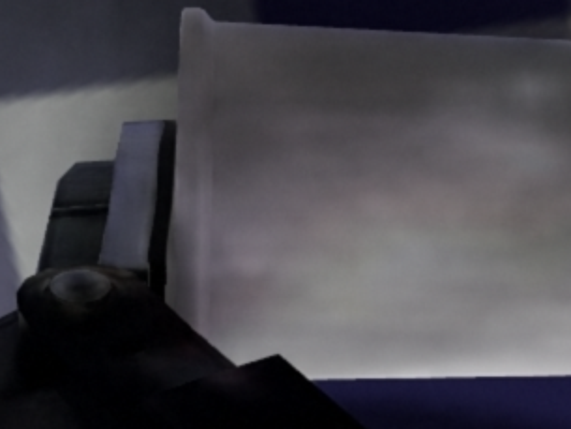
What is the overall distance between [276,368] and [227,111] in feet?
0.145

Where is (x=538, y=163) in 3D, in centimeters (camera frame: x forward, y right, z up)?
(13.9, 2.6, 0.5)

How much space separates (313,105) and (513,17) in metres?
0.062

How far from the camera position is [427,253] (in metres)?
0.138

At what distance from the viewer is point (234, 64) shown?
0.463ft

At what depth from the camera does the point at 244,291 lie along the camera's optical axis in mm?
137

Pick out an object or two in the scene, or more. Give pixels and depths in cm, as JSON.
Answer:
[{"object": "white container", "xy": [339, 175], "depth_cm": 13.6}]

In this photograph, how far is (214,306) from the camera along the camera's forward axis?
13.8cm

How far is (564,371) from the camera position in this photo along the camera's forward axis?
0.152m

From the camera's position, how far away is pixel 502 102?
141 millimetres

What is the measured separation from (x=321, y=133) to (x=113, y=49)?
2.50 inches

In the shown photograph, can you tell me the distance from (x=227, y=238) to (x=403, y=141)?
0.83 inches

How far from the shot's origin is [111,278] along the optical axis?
0.119 metres

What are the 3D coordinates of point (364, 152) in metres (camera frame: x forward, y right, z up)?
(0.137, 0.008, 0.006)

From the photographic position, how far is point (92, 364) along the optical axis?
0.353 ft
